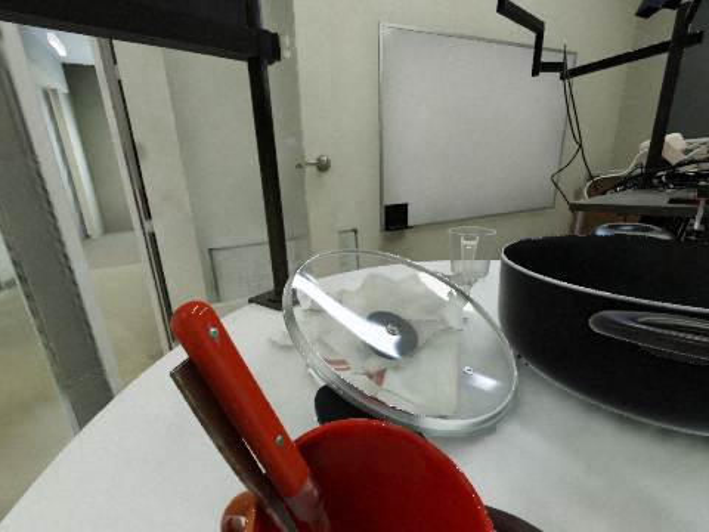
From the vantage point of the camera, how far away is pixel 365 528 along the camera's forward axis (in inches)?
6.67

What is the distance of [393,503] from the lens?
0.525ft

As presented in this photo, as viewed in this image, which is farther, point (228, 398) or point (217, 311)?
point (217, 311)

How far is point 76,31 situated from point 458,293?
0.522 metres

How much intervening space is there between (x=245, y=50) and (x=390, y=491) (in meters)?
0.486

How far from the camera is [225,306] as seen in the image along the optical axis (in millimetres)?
1525

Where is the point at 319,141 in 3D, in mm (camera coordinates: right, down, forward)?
(-201, -650, 1572)

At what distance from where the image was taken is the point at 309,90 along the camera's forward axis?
148.7 centimetres

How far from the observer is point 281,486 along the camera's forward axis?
0.117 meters

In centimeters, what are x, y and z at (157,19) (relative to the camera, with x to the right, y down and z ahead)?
(-22.3, -27.4, 31.9)

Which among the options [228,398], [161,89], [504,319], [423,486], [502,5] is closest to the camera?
[228,398]

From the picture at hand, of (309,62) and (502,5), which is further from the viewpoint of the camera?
(309,62)

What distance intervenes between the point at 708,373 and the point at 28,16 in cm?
62.2

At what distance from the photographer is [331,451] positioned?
0.151 metres

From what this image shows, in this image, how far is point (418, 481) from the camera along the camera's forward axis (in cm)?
14.7

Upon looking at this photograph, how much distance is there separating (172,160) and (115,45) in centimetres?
43.9

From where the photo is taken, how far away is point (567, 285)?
0.257 m
